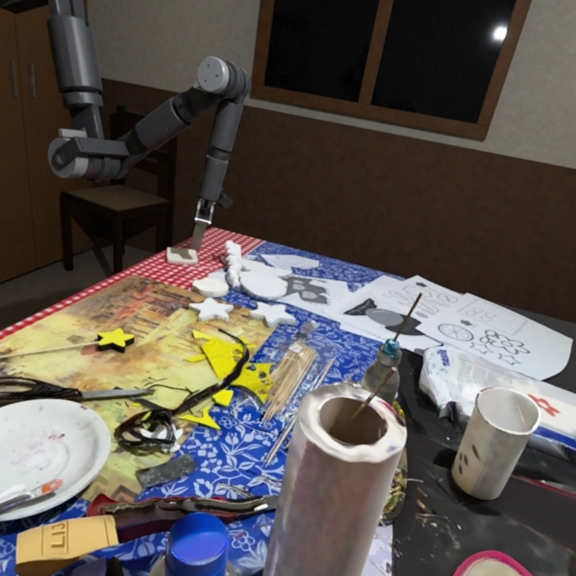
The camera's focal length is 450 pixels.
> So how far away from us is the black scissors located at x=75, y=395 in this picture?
roughly 53.6 centimeters
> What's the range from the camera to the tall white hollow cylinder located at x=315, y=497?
roughly 27.4 centimeters
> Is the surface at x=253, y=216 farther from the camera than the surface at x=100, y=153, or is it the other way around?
the surface at x=253, y=216
